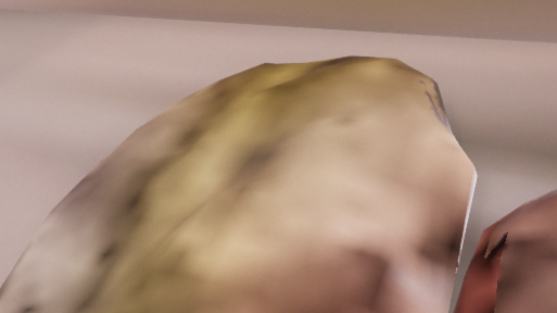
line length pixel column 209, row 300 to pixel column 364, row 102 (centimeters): 4
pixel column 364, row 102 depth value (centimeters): 9
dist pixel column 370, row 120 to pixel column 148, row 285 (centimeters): 4
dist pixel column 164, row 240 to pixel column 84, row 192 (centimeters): 3
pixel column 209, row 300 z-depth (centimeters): 6
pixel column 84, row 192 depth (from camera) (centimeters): 9
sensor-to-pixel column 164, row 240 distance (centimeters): 7
